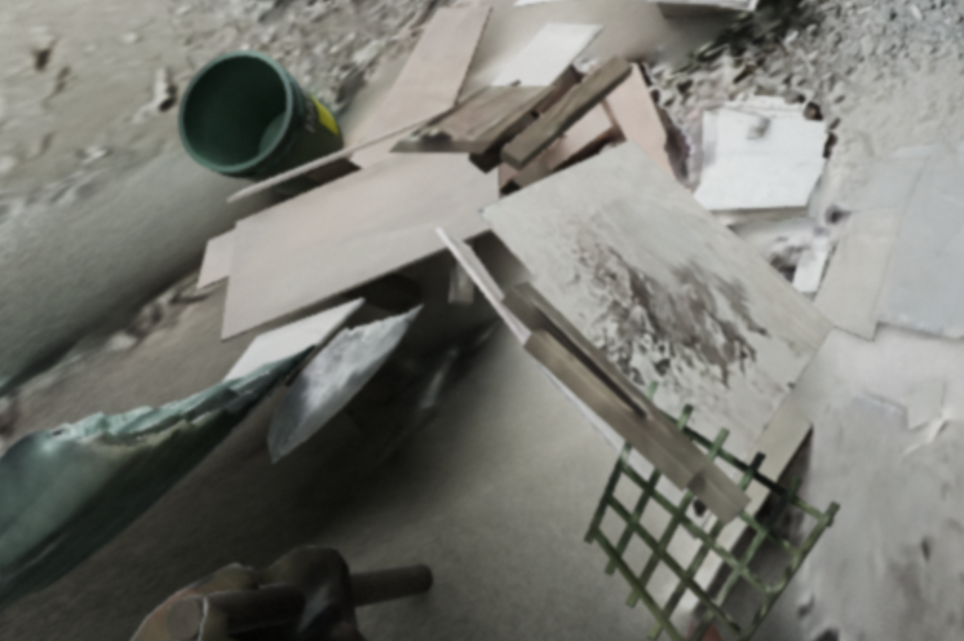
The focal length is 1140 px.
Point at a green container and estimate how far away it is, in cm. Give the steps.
Location: (222, 132)
Opposite edges: (181, 142), (306, 92)
Size in pixels = √((306 - 181)² + (142 - 92)²) = 135 px
True size ≈ 27.3 cm
Depth = focal length × true size / size in pixels = 1140 × 27.3 / 135 = 230.5 cm
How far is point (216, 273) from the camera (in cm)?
231.1
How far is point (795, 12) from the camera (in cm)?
231.1
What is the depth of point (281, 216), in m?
2.166
